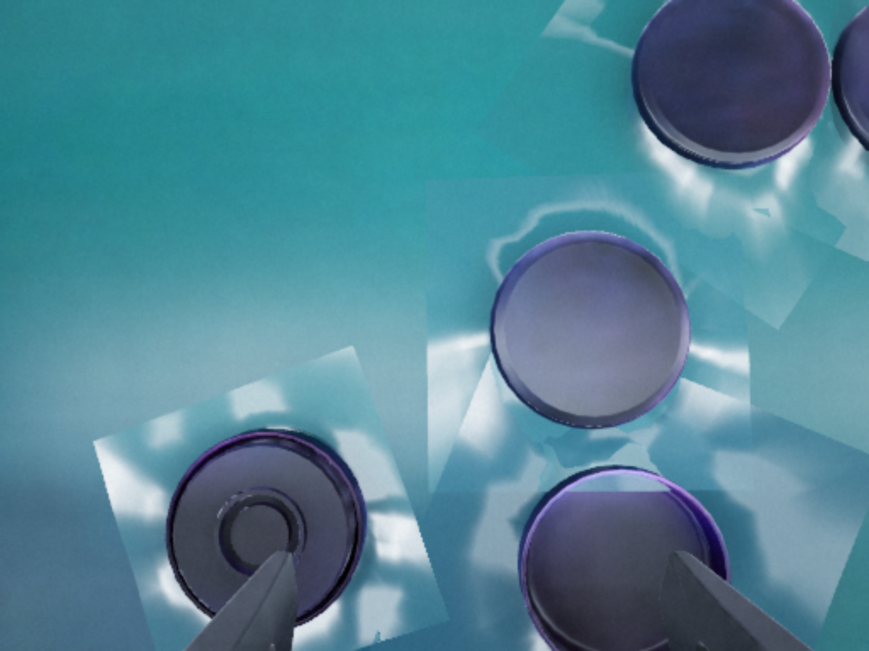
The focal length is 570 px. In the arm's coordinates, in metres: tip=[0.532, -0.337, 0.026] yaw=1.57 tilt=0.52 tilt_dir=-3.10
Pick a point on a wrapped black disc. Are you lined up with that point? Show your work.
Wrapped black disc: pixel (713, 155)
Spot straight below the gripper: (466, 491)
Error right in the image: about 0.078 m
Error up in the image: about 0.107 m
Image right, in the arm's axes = (cos(yaw), sin(yaw)) = (cos(1.57), sin(1.57)) = (0.001, 1.000)
Image up, in the arm's axes = (-sin(yaw), cos(yaw)) = (-1.000, 0.001)
Move = error right * image right + error up * image up = 0.078 * (0.001, 1.000) + 0.107 * (-1.000, 0.001) = (-0.107, 0.078) m
Target = tip + move = (0.532, -0.337) + (-0.107, 0.078) = (0.425, -0.259) m
Length of the move = sqrt((-0.107)^2 + 0.078^2) = 0.132 m
Lined up (within 0.02 m)? 0.132 >= 0.02, so no
